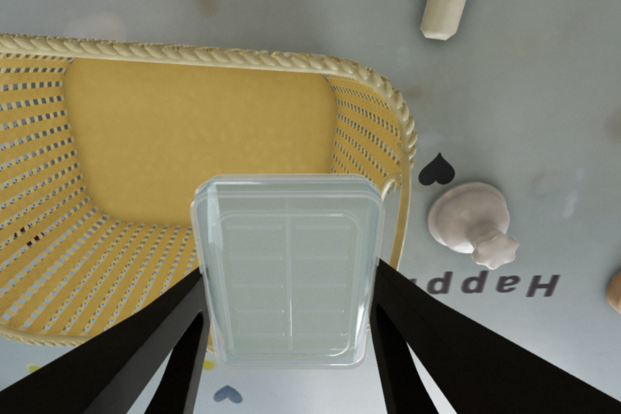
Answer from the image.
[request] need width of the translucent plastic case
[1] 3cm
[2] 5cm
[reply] 2
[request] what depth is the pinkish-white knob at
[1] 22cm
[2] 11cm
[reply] 1
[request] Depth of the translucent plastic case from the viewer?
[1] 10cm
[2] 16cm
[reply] 1
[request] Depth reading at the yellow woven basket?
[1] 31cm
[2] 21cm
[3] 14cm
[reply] 2
